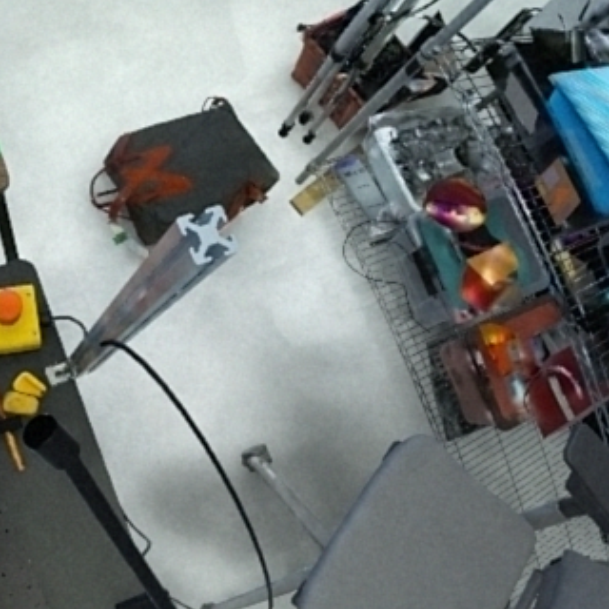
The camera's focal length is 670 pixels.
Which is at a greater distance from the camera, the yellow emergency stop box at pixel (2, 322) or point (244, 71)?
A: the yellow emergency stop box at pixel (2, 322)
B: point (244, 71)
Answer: B
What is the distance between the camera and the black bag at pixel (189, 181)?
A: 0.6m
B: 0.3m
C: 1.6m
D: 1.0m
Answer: C
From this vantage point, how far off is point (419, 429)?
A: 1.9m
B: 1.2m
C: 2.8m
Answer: A
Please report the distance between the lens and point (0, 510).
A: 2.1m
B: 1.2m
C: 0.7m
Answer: C
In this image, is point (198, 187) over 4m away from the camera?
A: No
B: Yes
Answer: A
